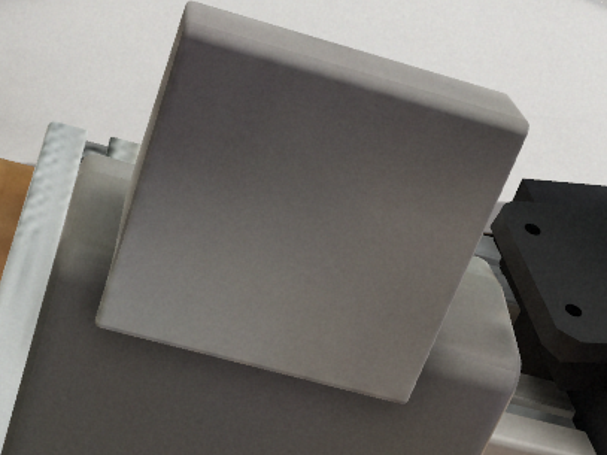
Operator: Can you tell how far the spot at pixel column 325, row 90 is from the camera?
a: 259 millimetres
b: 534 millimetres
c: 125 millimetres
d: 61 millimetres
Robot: a
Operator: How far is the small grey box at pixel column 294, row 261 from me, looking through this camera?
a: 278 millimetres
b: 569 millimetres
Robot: a
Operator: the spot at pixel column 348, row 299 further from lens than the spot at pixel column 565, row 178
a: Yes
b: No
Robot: b
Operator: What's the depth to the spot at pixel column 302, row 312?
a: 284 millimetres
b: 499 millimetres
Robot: a
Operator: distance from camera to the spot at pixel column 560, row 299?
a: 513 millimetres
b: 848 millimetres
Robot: a
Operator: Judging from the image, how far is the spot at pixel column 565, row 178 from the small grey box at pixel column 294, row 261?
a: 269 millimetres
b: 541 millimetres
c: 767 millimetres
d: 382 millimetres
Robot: b
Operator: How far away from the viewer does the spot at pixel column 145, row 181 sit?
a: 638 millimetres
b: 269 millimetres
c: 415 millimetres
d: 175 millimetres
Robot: b
